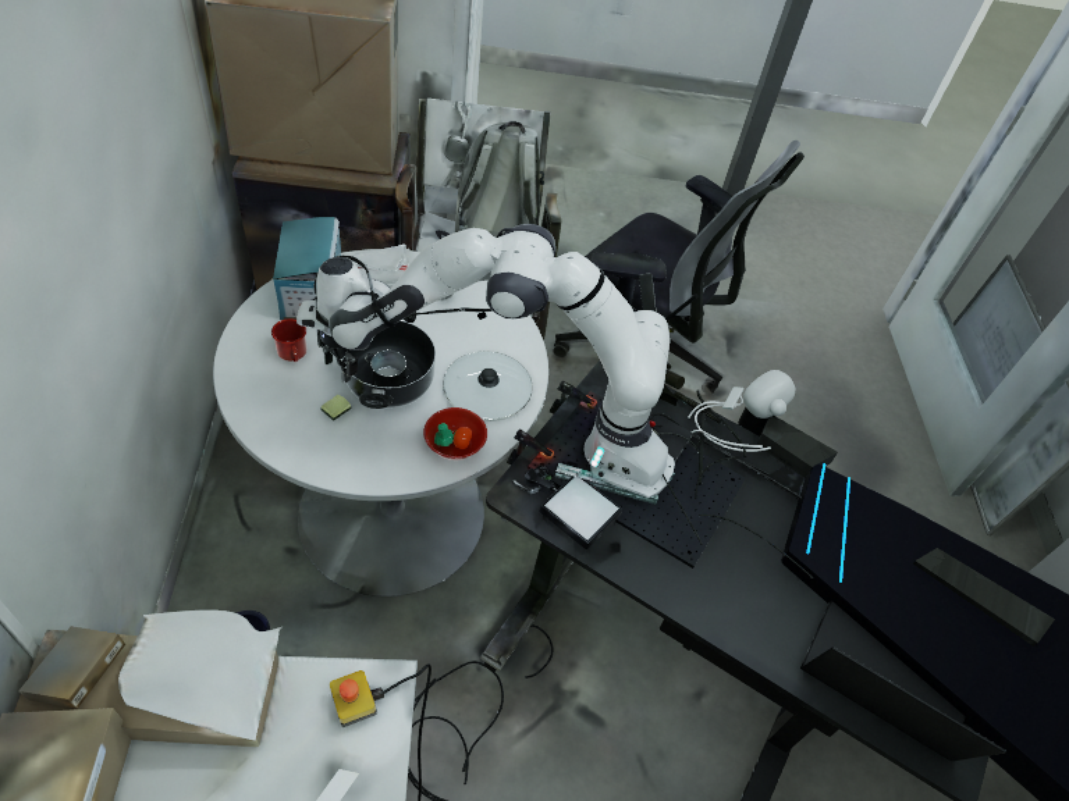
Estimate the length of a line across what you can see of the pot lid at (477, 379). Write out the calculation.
Real size ≈ 24.0 cm
Edges: (449, 367), (527, 402)
Size in the image = √((527 - 449)² + (402 - 367)²) = 85 px
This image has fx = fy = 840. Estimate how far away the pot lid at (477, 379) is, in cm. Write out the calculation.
Depth = focal length × real size / size in the image = 840 × 24.0 / 85 = 237.2 cm
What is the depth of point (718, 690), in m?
2.645
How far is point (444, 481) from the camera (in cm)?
211.5
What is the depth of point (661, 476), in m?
2.018
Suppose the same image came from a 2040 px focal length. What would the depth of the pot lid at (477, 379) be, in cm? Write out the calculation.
Depth = focal length × real size / size in the image = 2040 × 24.0 / 85 = 576.0 cm
